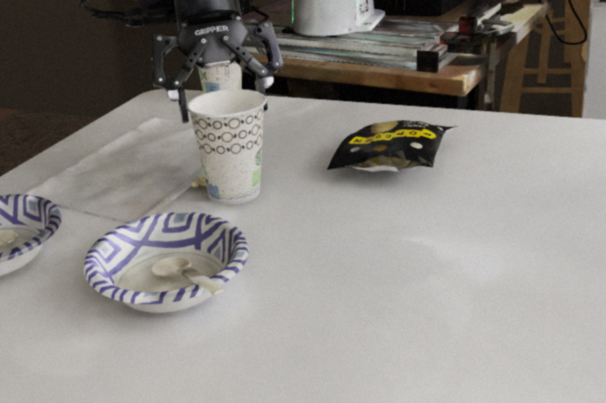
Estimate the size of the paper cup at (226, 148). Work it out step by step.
True size ≈ 13.3 cm
Edge pixels: (226, 89), (226, 204)
Size in the image = 204 - 89 = 115 px
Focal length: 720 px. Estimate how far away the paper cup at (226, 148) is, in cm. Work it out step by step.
Depth = focal length × true size / size in the image = 720 × 13.3 / 115 = 83.3 cm
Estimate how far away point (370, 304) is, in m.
0.614
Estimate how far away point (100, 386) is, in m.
0.544
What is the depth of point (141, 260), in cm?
70.2
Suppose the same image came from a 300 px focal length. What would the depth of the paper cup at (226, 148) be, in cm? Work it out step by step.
Depth = focal length × true size / size in the image = 300 × 13.3 / 115 = 34.7 cm
